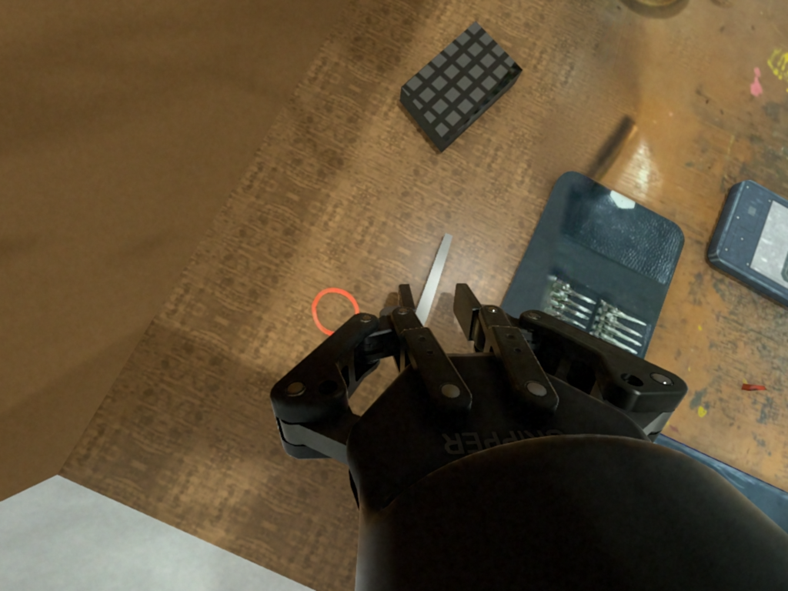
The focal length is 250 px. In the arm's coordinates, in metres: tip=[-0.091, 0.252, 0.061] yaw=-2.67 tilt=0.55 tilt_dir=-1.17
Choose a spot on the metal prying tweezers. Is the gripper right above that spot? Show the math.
Metal prying tweezers: at (429, 288)
Where the gripper would land: (429, 297)
Offset right in the picture ~ 0.000 m
Offset up in the picture ~ 0.007 m
Picture right, in the arm's axes = (cos(yaw), sin(yaw)) = (cos(-2.67), sin(-2.67)) = (-0.891, -0.454)
Picture up, in the arm's axes = (-sin(yaw), cos(yaw)) = (0.454, -0.891)
Move = offset right * picture right + offset up * picture up = 0.000 * (-0.891, -0.454) + 0.007 * (0.454, -0.891) = (0.003, -0.006) m
New position = tip + move = (-0.091, 0.252) + (0.003, -0.006) = (-0.088, 0.246) m
Distance to move = sqrt(0.003**2 + (-0.006)**2) = 0.007 m
Lined up (within 0.02 m)? 0.007 < 0.02, so yes
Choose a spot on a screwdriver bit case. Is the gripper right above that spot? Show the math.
Screwdriver bit case: at (622, 272)
Where the gripper would land: (429, 297)
Offset right in the picture ~ 0.149 m
Offset up in the picture ~ 0.016 m
Picture right, in the arm's axes = (cos(yaw), sin(yaw)) = (cos(-2.67), sin(-2.67)) = (-0.891, -0.454)
Picture up, in the arm's axes = (-sin(yaw), cos(yaw)) = (0.454, -0.891)
Move = offset right * picture right + offset up * picture up = 0.149 * (-0.891, -0.454) + 0.016 * (0.454, -0.891) = (-0.125, -0.082) m
New position = tip + move = (-0.091, 0.252) + (-0.125, -0.082) = (-0.216, 0.170) m
Distance to move = sqrt((-0.125)**2 + (-0.082)**2) = 0.149 m
Lined up (within 0.02 m)? 0.149 >= 0.02, so no
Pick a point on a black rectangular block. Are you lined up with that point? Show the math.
Black rectangular block: at (459, 86)
Where the gripper would land: (429, 297)
Offset right in the picture ~ 0.028 m
Offset up in the picture ~ 0.158 m
Picture right, in the arm's axes = (cos(yaw), sin(yaw)) = (cos(-2.67), sin(-2.67)) = (-0.891, -0.454)
Picture up, in the arm's axes = (-sin(yaw), cos(yaw)) = (0.454, -0.891)
Move = offset right * picture right + offset up * picture up = 0.028 * (-0.891, -0.454) + 0.158 * (0.454, -0.891) = (0.047, -0.153) m
New position = tip + move = (-0.091, 0.252) + (0.047, -0.153) = (-0.044, 0.099) m
Distance to move = sqrt(0.047**2 + (-0.153)**2) = 0.160 m
Lined up (within 0.02 m)? 0.160 >= 0.02, so no
